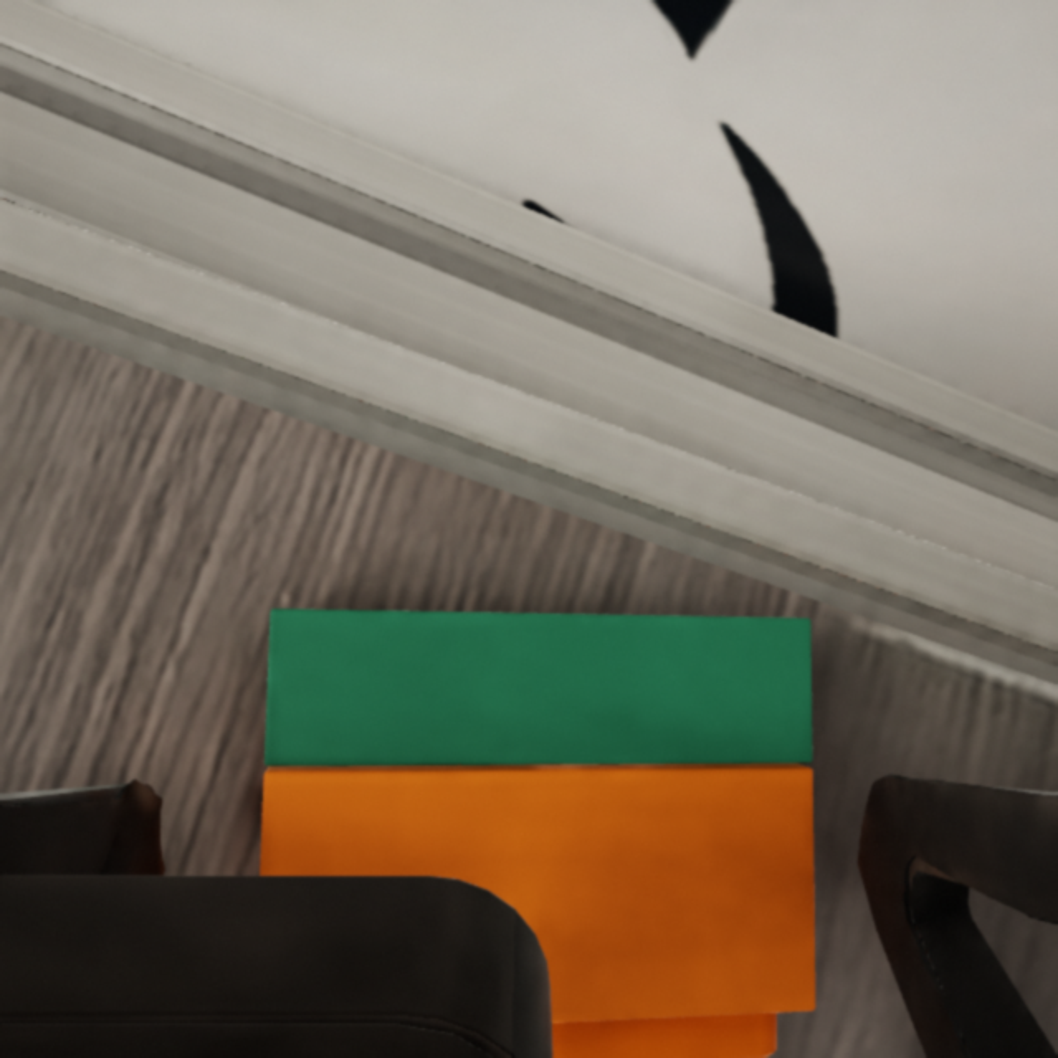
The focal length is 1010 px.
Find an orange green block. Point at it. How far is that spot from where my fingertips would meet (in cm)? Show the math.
Where the fingertips would meet: pixel (514, 841), depth ≈ 12.5 cm
Orange green block: pixel (328, 670), depth ≈ 11.4 cm
Forward = object depth − fingertip depth = 11.4 − 12.5 = -1.1 cm
Right of the fingertips ≈ -2.1 cm
Down from the fingertips ≈ -2.3 cm
Straight-line distance = √(forward² + right² + down²) = √((-1.1)² + (-2.1)² + (-2.3)²) = 3.3 cm
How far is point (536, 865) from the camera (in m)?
0.116
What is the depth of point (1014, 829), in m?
0.090
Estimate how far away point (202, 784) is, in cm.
14.3
